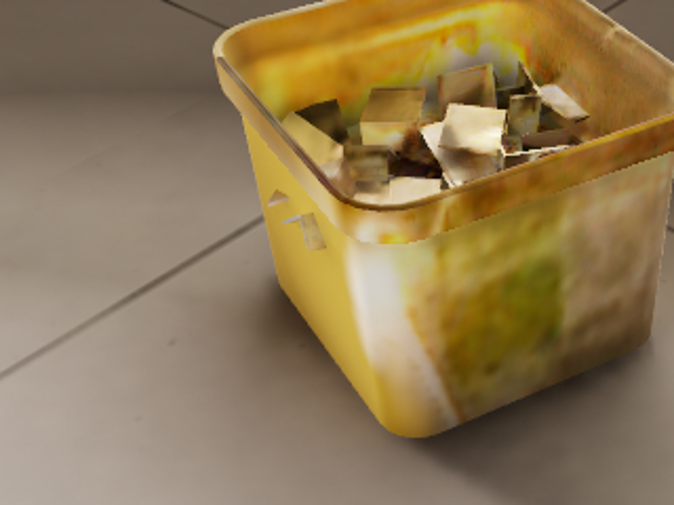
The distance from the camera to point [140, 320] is 49.3 centimetres.
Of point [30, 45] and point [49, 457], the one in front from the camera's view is point [49, 457].
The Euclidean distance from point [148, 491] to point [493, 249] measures 13.9 centimetres.
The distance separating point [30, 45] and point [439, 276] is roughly 36.3 centimetres.
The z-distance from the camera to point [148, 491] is 42.3 centimetres.
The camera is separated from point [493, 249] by 39.0 centimetres.
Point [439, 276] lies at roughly 38.7 centimetres from the camera.
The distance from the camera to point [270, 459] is 42.8 centimetres.
